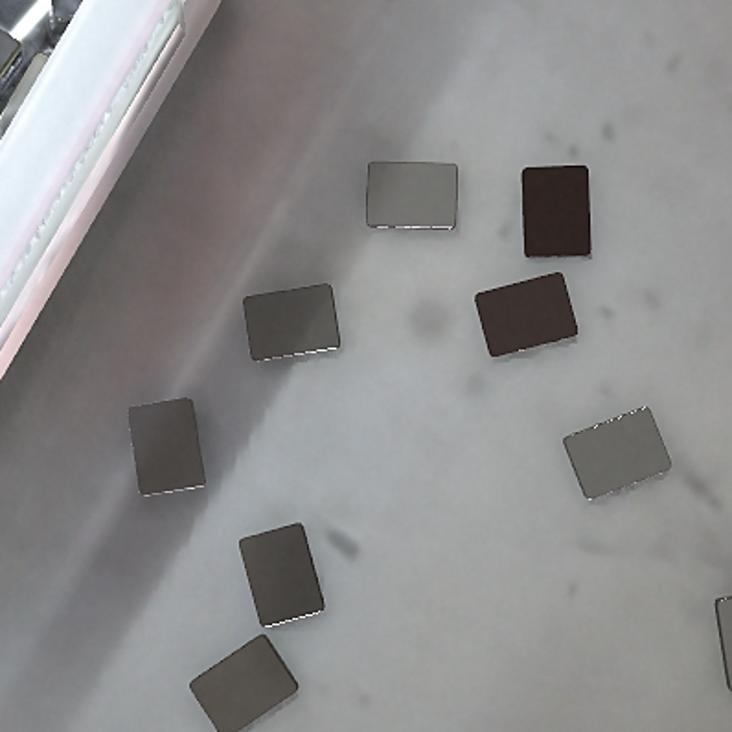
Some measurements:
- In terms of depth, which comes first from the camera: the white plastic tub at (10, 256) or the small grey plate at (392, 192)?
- the white plastic tub
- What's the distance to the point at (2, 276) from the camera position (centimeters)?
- approx. 14.1 centimeters
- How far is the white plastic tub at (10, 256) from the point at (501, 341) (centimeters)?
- approx. 9.6 centimeters
